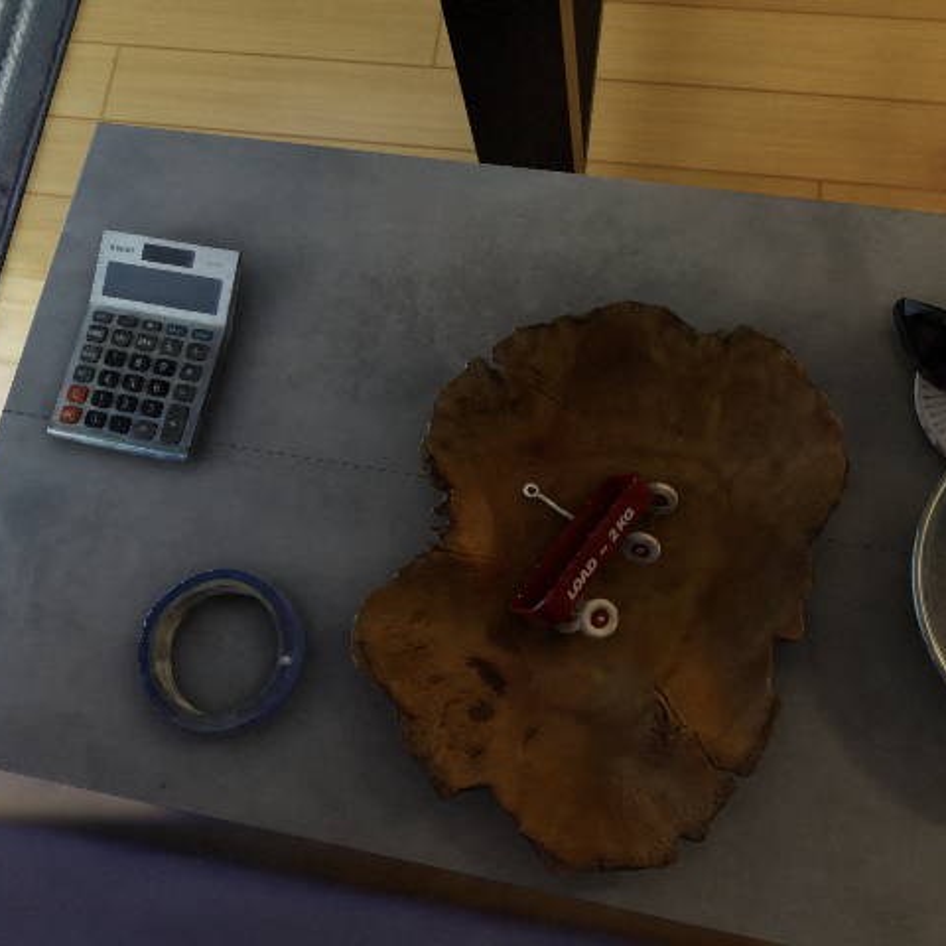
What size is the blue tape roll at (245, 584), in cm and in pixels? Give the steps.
Physical size ≈ 9.8 cm
Edges: (137, 651), (305, 651)
Size in pixels = 305 - 137 = 168 px
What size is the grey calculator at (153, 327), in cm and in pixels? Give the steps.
Physical size ≈ 14.2 cm
Edges: (119, 449), (179, 240)
Size in pixels = √((179 - 119)² + (449 - 240)²) = 217 px
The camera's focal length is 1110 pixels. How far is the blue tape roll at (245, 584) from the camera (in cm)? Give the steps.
Depth = focal length × physical size / size in pixels = 1110 × 9.8 / 168 = 64.8 cm
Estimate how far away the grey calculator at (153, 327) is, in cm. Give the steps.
Depth = focal length × physical size / size in pixels = 1110 × 14.2 / 217 = 72.6 cm
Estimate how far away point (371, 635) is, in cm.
61.6
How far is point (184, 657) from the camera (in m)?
0.675
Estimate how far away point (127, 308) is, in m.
0.731
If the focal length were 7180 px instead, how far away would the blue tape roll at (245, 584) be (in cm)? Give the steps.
Depth = focal length × physical size / size in pixels = 7180 × 9.8 / 168 = 418.8 cm
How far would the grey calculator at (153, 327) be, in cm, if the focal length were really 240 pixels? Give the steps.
Depth = focal length × physical size / size in pixels = 240 × 14.2 / 217 = 15.7 cm
